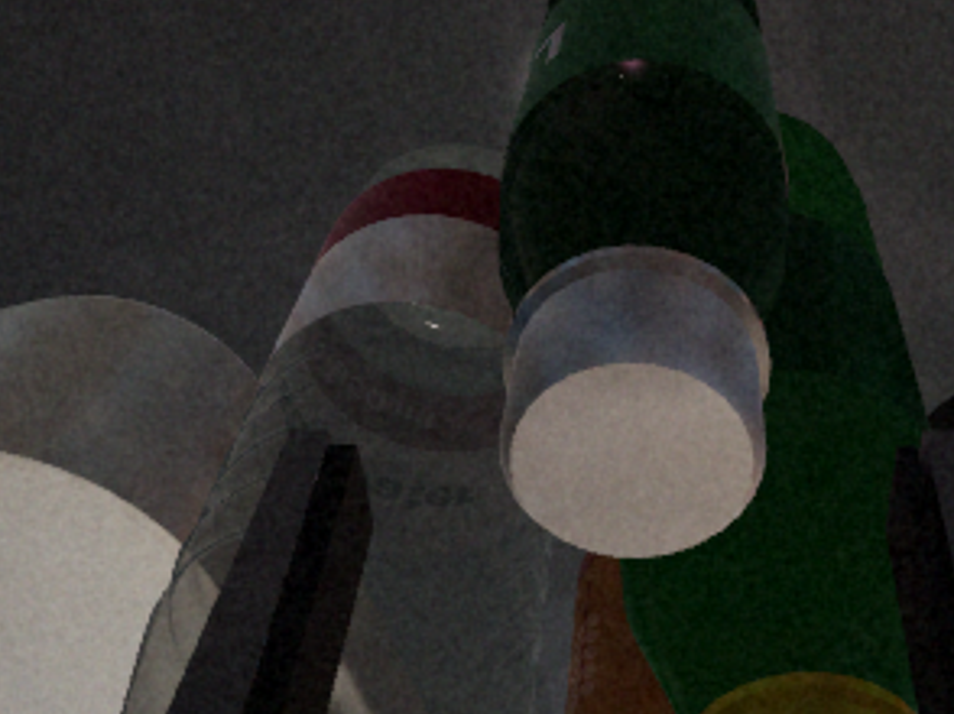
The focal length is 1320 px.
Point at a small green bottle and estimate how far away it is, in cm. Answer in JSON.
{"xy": [624, 287], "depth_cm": 14.9}
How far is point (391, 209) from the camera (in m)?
0.270
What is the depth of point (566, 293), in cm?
15.3
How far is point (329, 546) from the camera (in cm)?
12.3
